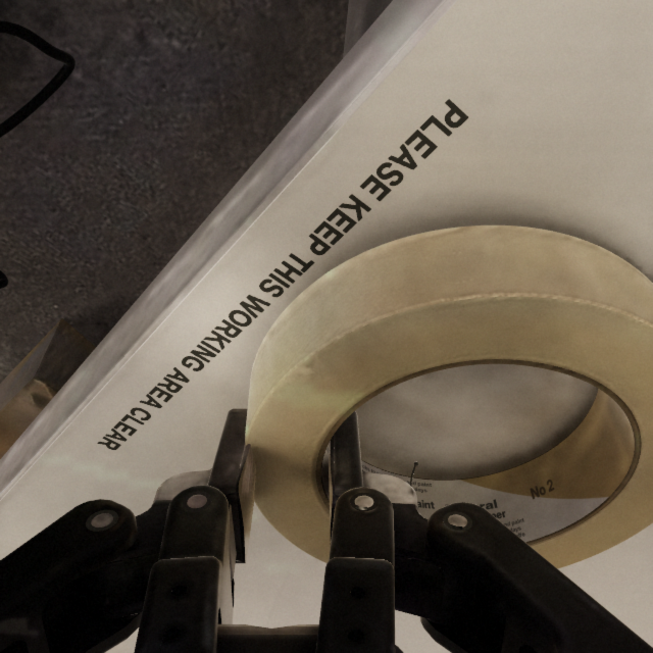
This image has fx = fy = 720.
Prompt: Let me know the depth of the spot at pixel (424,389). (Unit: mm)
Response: about 207 mm

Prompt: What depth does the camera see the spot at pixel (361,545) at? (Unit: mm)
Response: about 135 mm

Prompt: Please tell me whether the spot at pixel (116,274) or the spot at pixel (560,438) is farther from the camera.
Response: the spot at pixel (116,274)

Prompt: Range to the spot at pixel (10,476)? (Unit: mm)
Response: about 246 mm

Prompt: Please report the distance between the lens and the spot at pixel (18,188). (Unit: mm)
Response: about 1016 mm

